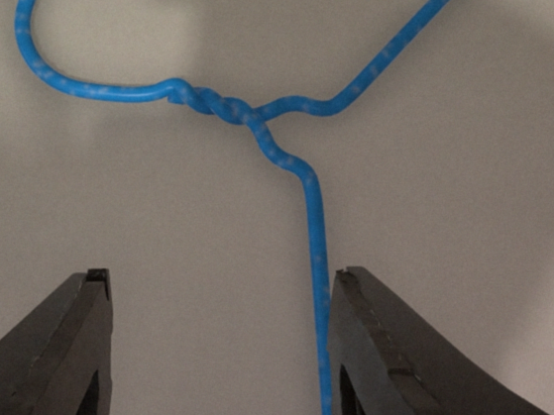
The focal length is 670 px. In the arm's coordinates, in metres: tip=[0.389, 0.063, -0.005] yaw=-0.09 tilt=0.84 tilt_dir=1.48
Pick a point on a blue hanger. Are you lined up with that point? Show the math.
Blue hanger: at (276, 108)
Where the gripper would land if it went straight down: (221, 320)
Offset right in the picture: about 0.014 m
Offset up in the picture: about 0.052 m
Picture right, in the arm's axes = (cos(yaw), sin(yaw)) = (cos(-0.09), sin(-0.09)) = (0.996, -0.090)
Picture up, in the arm's axes = (-sin(yaw), cos(yaw)) = (0.090, 0.996)
Move = offset right * picture right + offset up * picture up = 0.014 * (0.996, -0.090) + 0.052 * (0.090, 0.996) = (0.019, 0.051) m
Goal = tip + move = (0.389, 0.063) + (0.019, 0.051) = (0.408, 0.114) m
Length of the move = sqrt(0.019^2 + 0.051^2) = 0.054 m
Lined up (within 0.02 m)? 0.054 >= 0.02, so no
